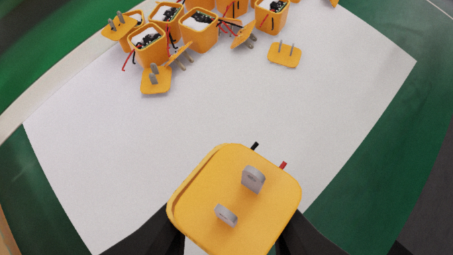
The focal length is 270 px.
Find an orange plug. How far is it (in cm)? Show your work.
Position in the image: (233, 196)
Opposite edges: (197, 175), (280, 234)
Apparent size = sqrt((280 - 197)**2 + (234 - 175)**2) = 102 px
Real size ~ 3.1 cm
Distance from the camera = focal length * real size / apparent size = 270 * 3.1 / 102 = 8.2 cm
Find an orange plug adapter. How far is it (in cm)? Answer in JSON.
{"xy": [154, 38], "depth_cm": 24.6}
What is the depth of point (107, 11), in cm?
33.5
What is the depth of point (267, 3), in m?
0.271
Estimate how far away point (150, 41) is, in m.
0.243
